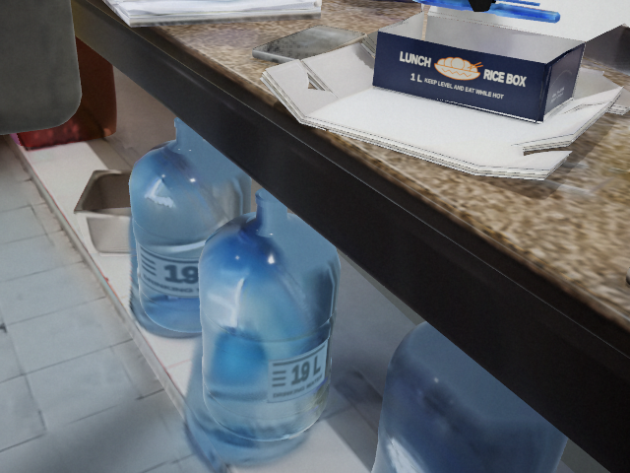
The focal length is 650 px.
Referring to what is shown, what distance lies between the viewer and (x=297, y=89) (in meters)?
0.619

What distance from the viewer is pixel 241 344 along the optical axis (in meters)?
1.152

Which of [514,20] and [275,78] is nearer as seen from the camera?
[275,78]

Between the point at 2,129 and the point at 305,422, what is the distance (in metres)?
1.037

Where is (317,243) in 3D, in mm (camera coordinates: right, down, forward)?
(4, 13, 1161)

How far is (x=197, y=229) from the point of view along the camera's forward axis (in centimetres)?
139.4

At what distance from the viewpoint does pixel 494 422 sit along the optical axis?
32.96 inches

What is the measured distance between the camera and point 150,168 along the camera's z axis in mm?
1394

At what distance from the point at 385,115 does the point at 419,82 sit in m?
0.074

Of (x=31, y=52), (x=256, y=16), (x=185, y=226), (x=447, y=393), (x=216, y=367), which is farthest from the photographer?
(x=185, y=226)

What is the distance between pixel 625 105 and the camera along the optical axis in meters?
0.667

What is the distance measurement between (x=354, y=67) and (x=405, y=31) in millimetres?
67

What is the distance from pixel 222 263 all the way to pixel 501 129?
642mm

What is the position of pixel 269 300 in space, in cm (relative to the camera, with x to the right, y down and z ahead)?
(-7.7, 10.7, 109.7)

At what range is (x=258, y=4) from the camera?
0.943 meters

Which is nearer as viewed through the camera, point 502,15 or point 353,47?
point 502,15

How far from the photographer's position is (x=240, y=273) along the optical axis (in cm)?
110.3
